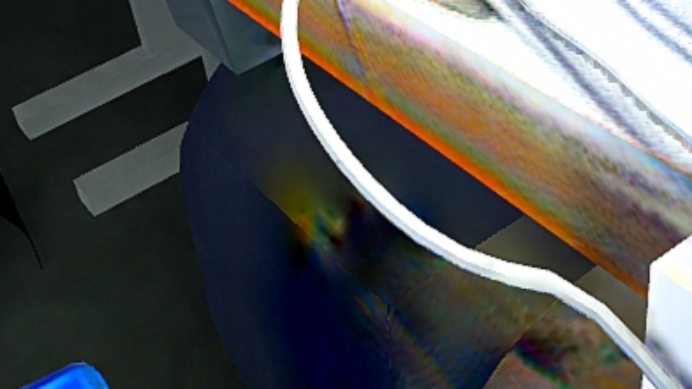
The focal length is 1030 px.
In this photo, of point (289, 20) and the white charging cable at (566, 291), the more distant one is point (289, 20).
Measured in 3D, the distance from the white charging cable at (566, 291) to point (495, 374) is 25.9 centimetres.
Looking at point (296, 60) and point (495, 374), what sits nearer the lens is point (296, 60).
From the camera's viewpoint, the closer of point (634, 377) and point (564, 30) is point (564, 30).
